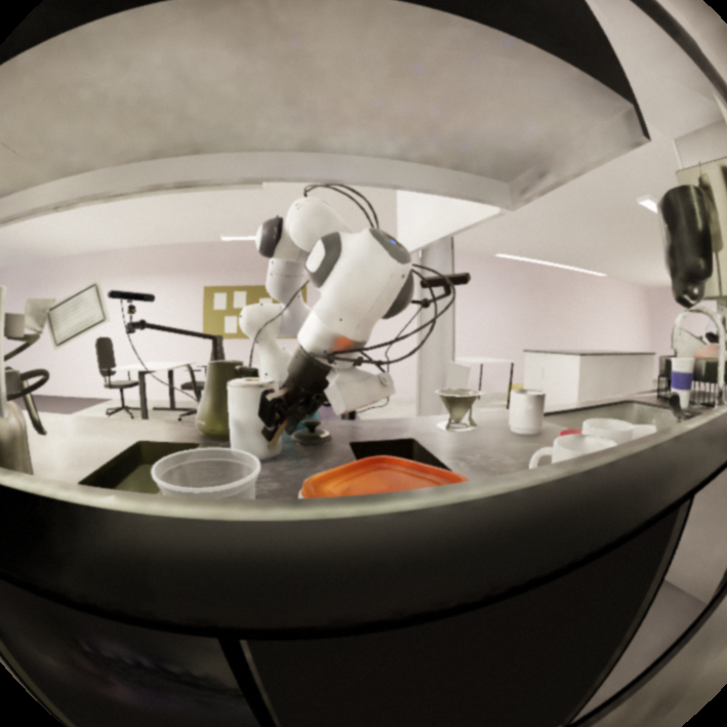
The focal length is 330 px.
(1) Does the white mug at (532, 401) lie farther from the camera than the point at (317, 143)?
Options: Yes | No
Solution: Yes
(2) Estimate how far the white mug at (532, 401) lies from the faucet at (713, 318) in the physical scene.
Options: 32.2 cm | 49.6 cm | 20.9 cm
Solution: 49.6 cm
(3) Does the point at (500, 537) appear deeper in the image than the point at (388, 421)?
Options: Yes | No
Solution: No
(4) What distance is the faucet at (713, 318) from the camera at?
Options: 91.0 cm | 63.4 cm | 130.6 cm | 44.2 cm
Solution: 44.2 cm
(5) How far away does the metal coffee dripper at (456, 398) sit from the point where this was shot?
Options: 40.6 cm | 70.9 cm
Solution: 70.9 cm
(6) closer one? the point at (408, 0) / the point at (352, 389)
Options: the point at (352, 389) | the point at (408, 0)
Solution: the point at (408, 0)
